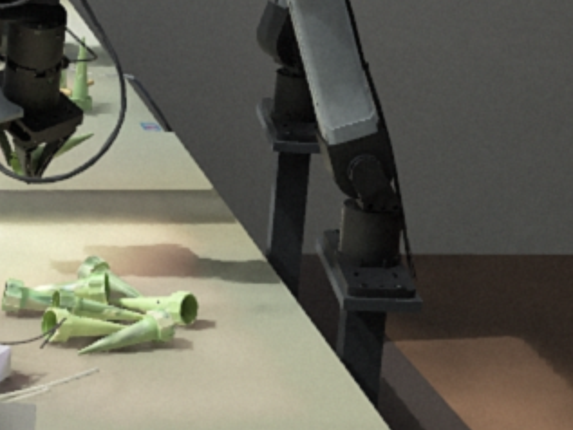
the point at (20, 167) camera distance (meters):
2.3
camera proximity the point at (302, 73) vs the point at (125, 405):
point at (125, 405)
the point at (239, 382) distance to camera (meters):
2.0
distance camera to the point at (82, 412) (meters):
1.9
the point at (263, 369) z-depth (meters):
2.1
